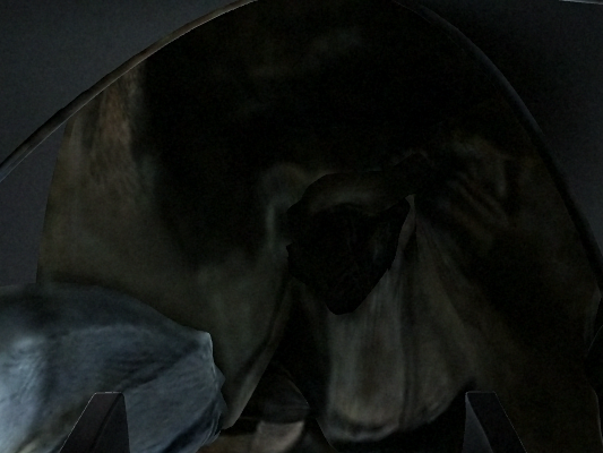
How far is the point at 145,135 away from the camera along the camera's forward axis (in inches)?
15.99

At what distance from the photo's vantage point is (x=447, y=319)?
38.4 cm

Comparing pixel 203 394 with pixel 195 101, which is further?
pixel 195 101

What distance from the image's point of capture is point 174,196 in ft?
1.250

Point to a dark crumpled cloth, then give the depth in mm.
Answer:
(365, 215), 336 mm

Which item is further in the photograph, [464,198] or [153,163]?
[464,198]

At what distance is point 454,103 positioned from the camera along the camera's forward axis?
367mm

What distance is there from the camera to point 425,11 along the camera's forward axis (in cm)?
15.2

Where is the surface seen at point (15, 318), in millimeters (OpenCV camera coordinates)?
(-106, 34, 234)

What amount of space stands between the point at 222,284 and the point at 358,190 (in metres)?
0.092

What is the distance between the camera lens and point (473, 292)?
16.97 inches

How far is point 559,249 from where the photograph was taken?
0.387 metres

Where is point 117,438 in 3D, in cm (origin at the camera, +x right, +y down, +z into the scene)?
(-4.5, 5.2, 15.4)

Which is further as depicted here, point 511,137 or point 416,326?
point 511,137

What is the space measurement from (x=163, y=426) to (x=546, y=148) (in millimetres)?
206

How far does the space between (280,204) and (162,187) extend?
0.260 ft

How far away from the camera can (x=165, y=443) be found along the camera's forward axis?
0.279 metres

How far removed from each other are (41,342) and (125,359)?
0.044m
